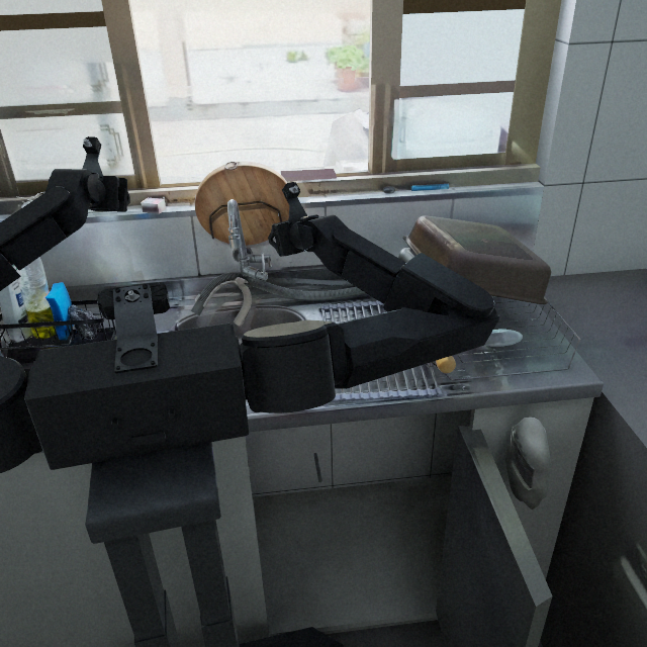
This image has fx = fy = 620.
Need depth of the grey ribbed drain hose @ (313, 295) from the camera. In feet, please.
5.2

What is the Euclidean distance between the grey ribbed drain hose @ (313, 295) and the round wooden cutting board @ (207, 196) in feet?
1.2

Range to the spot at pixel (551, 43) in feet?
4.9

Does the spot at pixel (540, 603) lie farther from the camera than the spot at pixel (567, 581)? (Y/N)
N

